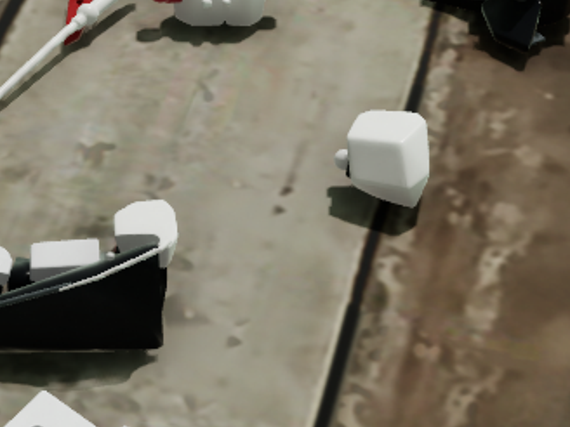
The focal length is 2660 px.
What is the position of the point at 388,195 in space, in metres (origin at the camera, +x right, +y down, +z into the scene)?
(0.022, -0.004, 0.554)

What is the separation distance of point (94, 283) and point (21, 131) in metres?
0.081

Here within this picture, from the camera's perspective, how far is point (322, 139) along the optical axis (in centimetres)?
57.9

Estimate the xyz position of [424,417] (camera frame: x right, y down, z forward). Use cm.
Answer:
(2.6, 3.9, 50.4)

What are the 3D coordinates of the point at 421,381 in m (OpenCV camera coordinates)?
(0.026, 0.032, 0.513)

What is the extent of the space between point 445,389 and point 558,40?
131 millimetres

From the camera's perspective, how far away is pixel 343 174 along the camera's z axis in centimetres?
56.8

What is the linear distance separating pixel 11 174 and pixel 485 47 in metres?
0.118

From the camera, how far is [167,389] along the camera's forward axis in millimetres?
508

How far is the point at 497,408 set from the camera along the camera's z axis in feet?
1.664

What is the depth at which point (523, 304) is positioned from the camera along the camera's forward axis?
1.752 feet

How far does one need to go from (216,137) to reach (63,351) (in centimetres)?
8.2

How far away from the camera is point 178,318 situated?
526 millimetres

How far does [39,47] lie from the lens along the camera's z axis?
0.605 metres

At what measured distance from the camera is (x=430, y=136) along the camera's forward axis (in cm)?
58.1

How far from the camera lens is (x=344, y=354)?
1.702 ft
